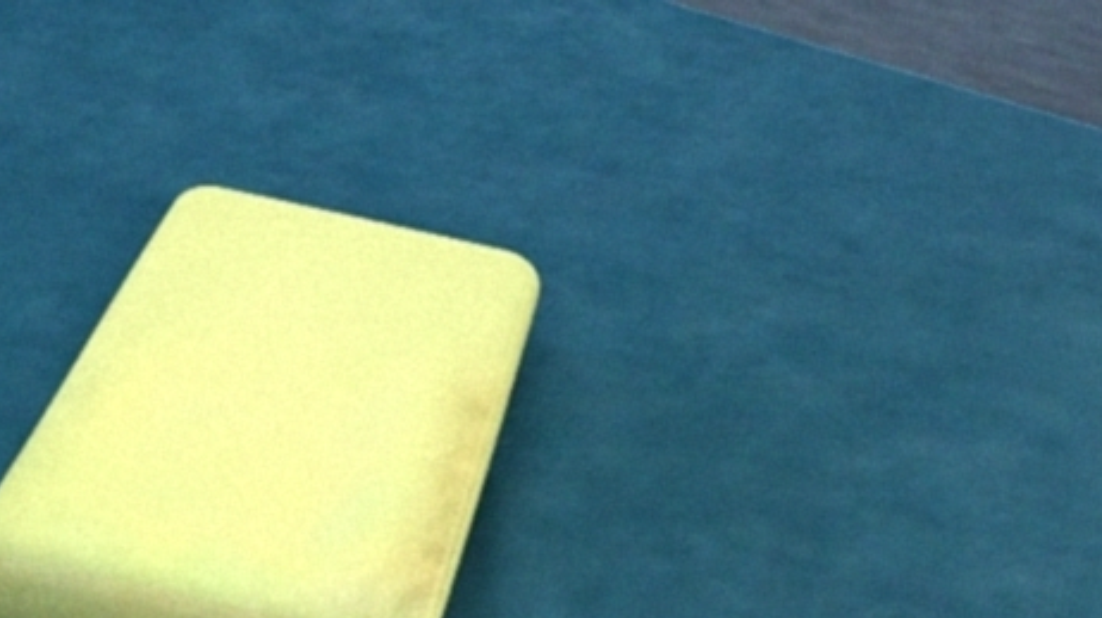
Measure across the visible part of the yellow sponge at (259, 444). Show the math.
True span ≈ 7.2 cm
Edges: (55, 396), (479, 496)
Span in pixels = √((479 − 55)² + (496 − 396)²) = 436 px
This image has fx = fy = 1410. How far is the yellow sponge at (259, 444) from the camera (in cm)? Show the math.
Distance from the camera = focal length × true span / span in pixels = 1410 × 7.2 / 436 = 23.3 cm
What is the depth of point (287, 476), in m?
0.231
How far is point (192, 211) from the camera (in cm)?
26.9
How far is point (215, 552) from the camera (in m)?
0.217
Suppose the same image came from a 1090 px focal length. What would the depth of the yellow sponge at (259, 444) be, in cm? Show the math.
Distance from the camera = focal length × true span / span in pixels = 1090 × 7.2 / 436 = 18.0 cm
